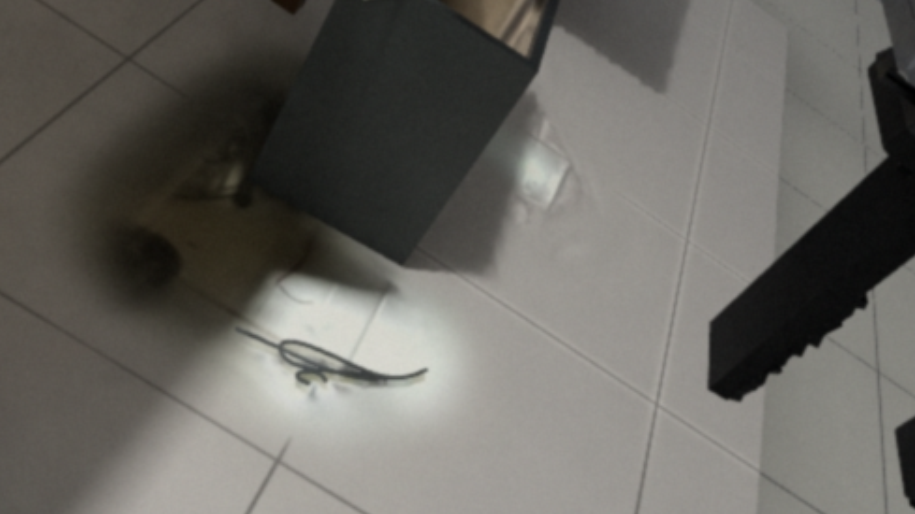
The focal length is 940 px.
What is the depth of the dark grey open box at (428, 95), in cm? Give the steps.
Real size ≈ 21.1 cm
Opposite edges: (318, 33), (495, 133)
Size in pixels = √((495 − 318)² + (133 − 33)²) = 203 px
Distance = focal length × real size / size in pixels = 940 × 21.1 / 203 = 97.7 cm
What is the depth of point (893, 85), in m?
0.188
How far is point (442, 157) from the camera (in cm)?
104.5
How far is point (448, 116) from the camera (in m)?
1.007
